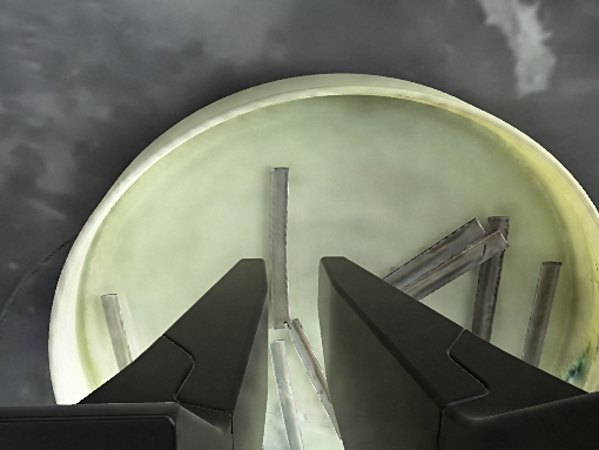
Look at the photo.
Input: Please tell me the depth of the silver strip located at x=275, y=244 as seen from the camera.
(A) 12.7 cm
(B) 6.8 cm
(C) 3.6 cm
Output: (A) 12.7 cm
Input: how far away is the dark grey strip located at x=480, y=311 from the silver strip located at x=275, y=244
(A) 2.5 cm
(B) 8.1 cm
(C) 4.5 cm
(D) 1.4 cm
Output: (C) 4.5 cm
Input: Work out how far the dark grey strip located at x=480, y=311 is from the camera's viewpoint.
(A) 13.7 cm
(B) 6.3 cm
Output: (A) 13.7 cm
